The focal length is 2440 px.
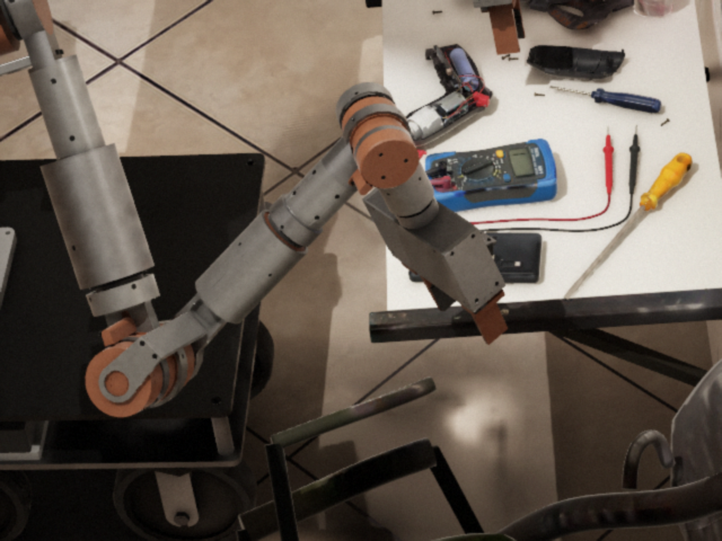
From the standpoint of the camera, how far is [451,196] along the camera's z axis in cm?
272.4

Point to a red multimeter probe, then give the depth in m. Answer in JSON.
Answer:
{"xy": [608, 159], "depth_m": 2.773}

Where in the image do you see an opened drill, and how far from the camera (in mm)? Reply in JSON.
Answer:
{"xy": [425, 124], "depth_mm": 2811}

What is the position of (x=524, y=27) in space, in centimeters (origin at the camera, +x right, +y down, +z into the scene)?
(19.9, -29.6, 297.2)

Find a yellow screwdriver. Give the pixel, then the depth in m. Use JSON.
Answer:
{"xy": [676, 176], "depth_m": 2.727}

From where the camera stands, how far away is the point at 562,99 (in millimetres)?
2870

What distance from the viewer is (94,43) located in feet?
13.392

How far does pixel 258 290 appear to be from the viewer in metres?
2.300

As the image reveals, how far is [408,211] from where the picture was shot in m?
2.346

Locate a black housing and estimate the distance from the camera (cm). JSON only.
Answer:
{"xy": [588, 63], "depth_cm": 290.5}

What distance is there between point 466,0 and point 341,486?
0.700 metres

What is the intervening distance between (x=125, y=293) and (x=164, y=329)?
4.9 centimetres

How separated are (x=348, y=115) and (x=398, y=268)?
1.507ft

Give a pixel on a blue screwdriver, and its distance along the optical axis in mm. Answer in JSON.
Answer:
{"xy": [653, 106], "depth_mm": 2823}

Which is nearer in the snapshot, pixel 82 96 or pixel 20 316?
pixel 82 96

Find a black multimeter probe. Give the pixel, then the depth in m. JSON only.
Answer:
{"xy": [635, 152], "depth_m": 2.776}

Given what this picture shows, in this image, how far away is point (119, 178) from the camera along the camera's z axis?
2.271 m

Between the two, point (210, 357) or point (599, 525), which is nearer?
point (599, 525)

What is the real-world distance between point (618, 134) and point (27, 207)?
852mm

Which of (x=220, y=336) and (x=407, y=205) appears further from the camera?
(x=220, y=336)

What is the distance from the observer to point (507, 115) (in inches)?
112.56

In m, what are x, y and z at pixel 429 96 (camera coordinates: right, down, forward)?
(0.081, -0.207, 2.897)

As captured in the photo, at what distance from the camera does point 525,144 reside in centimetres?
277.2
